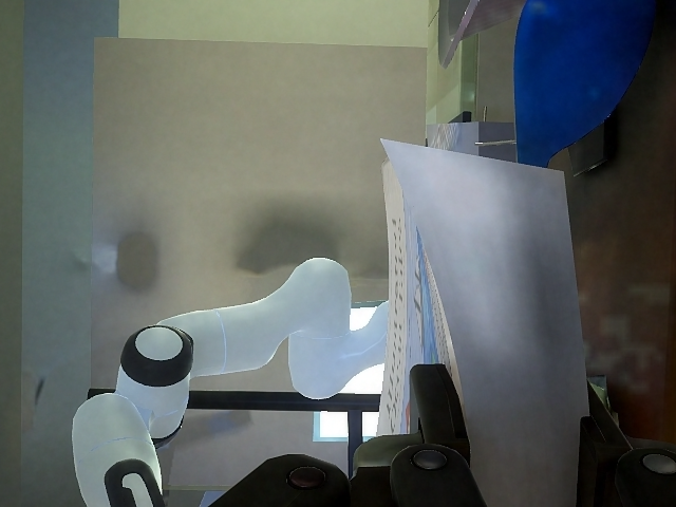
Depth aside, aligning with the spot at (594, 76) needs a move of 79 millimeters to the right and 54 millimeters up.
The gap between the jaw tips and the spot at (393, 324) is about 147 millimeters.
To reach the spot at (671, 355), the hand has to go right.
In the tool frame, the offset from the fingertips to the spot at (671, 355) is 105 millimeters to the right, 58 millimeters down and 167 millimeters forward.
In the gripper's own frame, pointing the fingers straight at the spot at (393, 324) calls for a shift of 13 millimeters to the left and 36 millimeters down.
